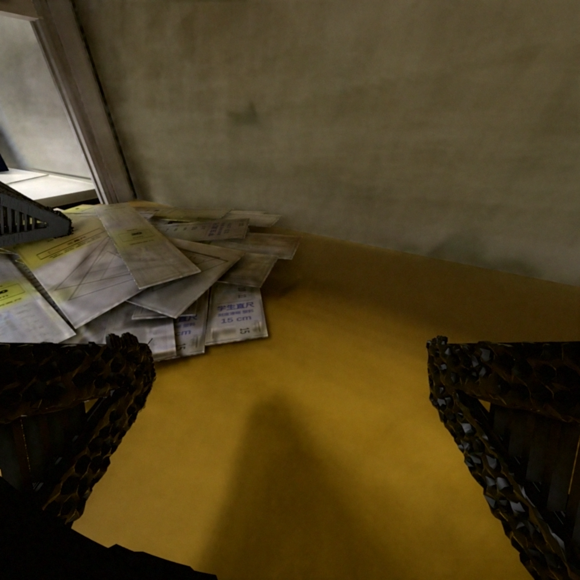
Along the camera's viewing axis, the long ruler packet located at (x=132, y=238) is 8.9 inches out.
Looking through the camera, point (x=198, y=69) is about 12.1 inches away.
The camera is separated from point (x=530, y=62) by 7.0 inches.
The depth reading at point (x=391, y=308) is 7.4 inches.
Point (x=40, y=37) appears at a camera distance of 13.2 inches.
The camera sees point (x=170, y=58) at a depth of 12.7 inches.
